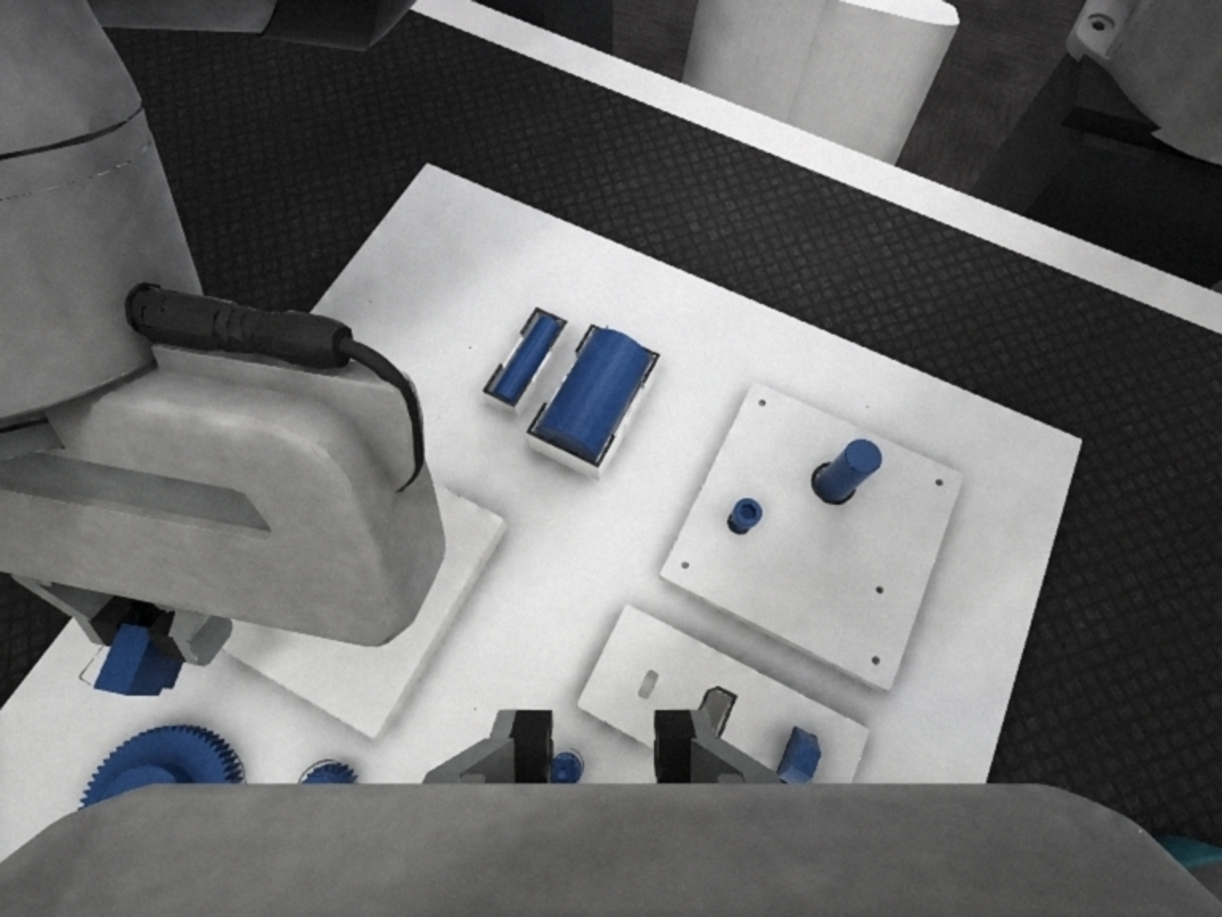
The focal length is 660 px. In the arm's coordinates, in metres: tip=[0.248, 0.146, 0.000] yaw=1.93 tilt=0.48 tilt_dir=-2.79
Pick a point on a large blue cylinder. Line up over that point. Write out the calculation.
Large blue cylinder: at (599, 401)
Where the gripper would land: (605, 721)
Gap right in the image ≈ -0.003 m
Gap up in the image ≈ 0.136 m
Image right, in the arm's axes = (cos(yaw), sin(yaw)) = (cos(1.93), sin(1.93)) = (-0.352, 0.936)
Image up, in the arm's axes = (-sin(yaw), cos(yaw)) = (-0.936, -0.352)
Move = gap right × image right + gap up × image up = -0.003 × (-0.352, 0.936) + 0.136 × (-0.936, -0.352) = (-0.126, -0.051) m
New position = tip + move = (0.248, 0.146) + (-0.126, -0.051) = (0.122, 0.095) m
Distance to move = √((-0.126)² + (-0.051)²) = 0.136 m
Lined up before moving (within 0.02 m)? 0.136 ≥ 0.02, so no
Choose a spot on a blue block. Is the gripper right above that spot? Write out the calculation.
Blue block: at (136, 669)
Where the gripper would land: (605, 721)
Gap right in the image ≈ -0.150 m
Gap up in the image ≈ 0.018 m
Image right, in the arm's axes = (cos(yaw), sin(yaw)) = (cos(1.93), sin(1.93)) = (-0.352, 0.936)
Image up, in the arm's axes = (-sin(yaw), cos(yaw)) = (-0.936, -0.352)
Move = gap right × image right + gap up × image up = -0.150 × (-0.352, 0.936) + 0.018 × (-0.936, -0.352) = (0.036, -0.147) m
New position = tip + move = (0.248, 0.146) + (0.036, -0.147) = (0.284, -0.001) m
Distance to move = √(0.036² + (-0.147)²) = 0.151 m
Lined up (within 0.02 m)? 0.151 ≥ 0.02, so no
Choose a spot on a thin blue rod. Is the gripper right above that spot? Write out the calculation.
Thin blue rod: at (522, 368)
Where the gripper would land: (605, 721)
Gap right in the image ≈ -0.041 m
Gap up in the image ≈ 0.162 m
Image right, in the arm's axes = (cos(yaw), sin(yaw)) = (cos(1.93), sin(1.93)) = (-0.352, 0.936)
Image up, in the arm's axes = (-sin(yaw), cos(yaw)) = (-0.936, -0.352)
Move = gap right × image right + gap up × image up = -0.041 × (-0.352, 0.936) + 0.162 × (-0.936, -0.352) = (-0.137, -0.095) m
New position = tip + move = (0.248, 0.146) + (-0.137, -0.095) = (0.111, 0.051) m
Distance to move = √((-0.137)² + (-0.095)²) = 0.167 m
Lined up (within 0.02 m)? 0.167 ≥ 0.02, so no
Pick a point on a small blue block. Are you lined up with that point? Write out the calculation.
Small blue block: at (805, 745)
Where the gripper would land: (605, 721)
Gap right in the image ≈ 0.078 m
Gap up in the image ≈ -0.009 m
Image right, in the arm's axes = (cos(yaw), sin(yaw)) = (cos(1.93), sin(1.93)) = (-0.352, 0.936)
Image up, in the arm's axes = (-sin(yaw), cos(yaw)) = (-0.936, -0.352)
Move = gap right × image right + gap up × image up = 0.078 × (-0.352, 0.936) + (-0.009) × (-0.936, -0.352) = (-0.019, 0.076) m
New position = tip + move = (0.248, 0.146) + (-0.019, 0.076) = (0.229, 0.222) m
Distance to move = √((-0.019)² + 0.076²) = 0.078 m
Lined up (within 0.02 m)? 0.078 ≥ 0.02, so no
